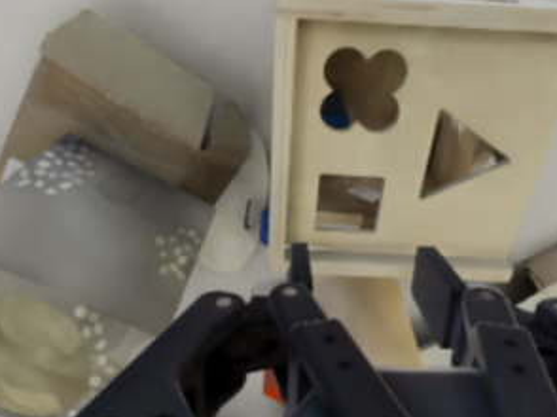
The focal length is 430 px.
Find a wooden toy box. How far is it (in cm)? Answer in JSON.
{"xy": [421, 148], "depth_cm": 21.7}
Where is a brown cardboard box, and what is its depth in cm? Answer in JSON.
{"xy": [63, 93], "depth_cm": 27.9}
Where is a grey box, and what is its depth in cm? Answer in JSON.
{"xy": [16, 336], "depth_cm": 21.1}
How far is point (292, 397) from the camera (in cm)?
10.5
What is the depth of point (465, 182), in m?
0.227
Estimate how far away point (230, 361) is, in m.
0.117
